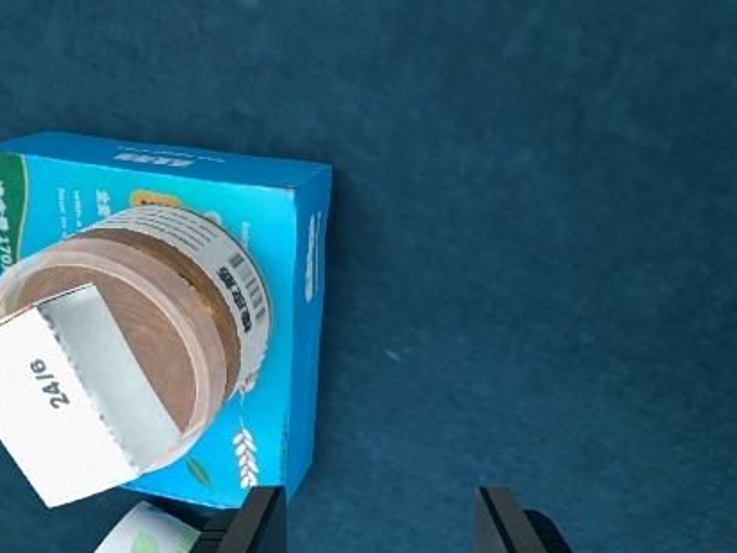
Question: What depth does the camera see the round tub at pixel [222, 275] at (inches)?
Answer: About 9.5 inches

Question: What depth does the camera see the small white box at pixel [111, 425] at (inches)?
Answer: About 7.9 inches

Question: What depth does the camera see pixel [77, 320] at (inches)?
Answer: About 7.9 inches

Question: What depth does the camera see pixel [275, 395] at (inches)?
Answer: About 11.4 inches

Question: What depth does the camera see pixel [300, 416] at (inches)?
Answer: About 12.4 inches

Question: What depth does the camera see pixel [49, 165] at (inches)?
Answer: About 11.0 inches

Question: Is pixel [182, 148] less than 5 inches away from where the picture was taken?
Answer: Nope

Question: camera-to-pixel [59, 234] minus camera-to-pixel [61, 375] (inches)?
Answer: About 3.7 inches

